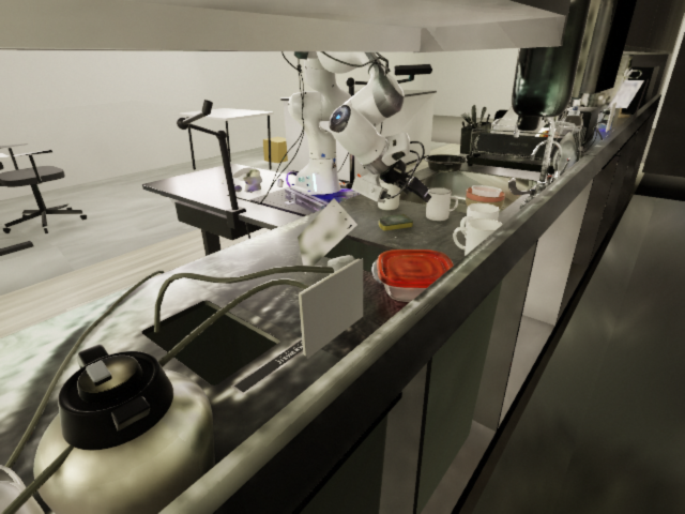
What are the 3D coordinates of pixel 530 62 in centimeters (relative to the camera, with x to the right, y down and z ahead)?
(44.5, -46.1, 95.1)

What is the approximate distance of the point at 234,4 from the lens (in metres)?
0.50

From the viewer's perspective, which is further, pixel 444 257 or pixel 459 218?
pixel 459 218

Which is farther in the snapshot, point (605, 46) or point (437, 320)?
point (605, 46)

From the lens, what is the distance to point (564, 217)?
1783mm

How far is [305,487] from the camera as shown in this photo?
440mm

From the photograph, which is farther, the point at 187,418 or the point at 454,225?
the point at 454,225

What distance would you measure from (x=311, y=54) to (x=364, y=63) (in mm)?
310

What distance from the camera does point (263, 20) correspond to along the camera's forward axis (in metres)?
0.60

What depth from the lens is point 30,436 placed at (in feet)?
1.73

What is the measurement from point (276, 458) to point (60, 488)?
0.19 meters

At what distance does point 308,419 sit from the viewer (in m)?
0.42

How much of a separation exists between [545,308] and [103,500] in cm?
203.7

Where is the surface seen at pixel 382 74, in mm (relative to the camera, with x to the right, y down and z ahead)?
(97, -440, 967)

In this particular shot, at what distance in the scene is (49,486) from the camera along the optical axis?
353mm

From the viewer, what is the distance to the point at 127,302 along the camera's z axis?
826mm

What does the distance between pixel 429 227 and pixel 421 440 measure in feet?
1.98
